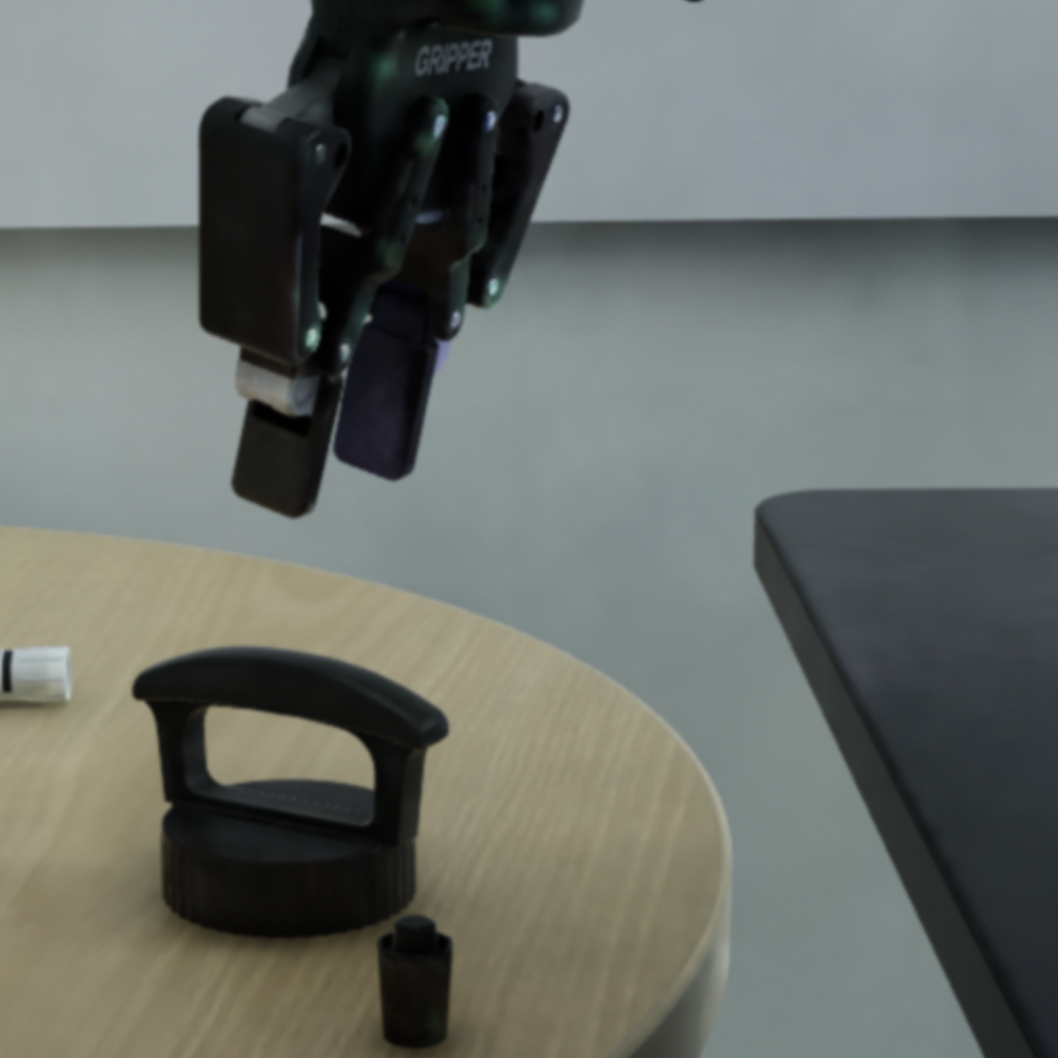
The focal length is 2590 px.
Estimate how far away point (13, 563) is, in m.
1.064
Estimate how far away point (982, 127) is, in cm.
111.2
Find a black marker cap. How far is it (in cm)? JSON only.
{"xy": [412, 966], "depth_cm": 59.6}
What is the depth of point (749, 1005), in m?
1.243
